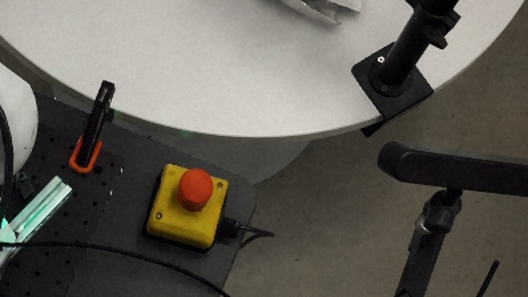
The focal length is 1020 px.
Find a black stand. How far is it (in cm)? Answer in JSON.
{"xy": [389, 69], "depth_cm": 128.5}
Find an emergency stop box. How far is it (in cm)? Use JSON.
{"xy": [176, 219], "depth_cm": 111.9}
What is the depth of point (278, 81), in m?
1.317
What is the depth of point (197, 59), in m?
1.317
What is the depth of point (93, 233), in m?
1.172
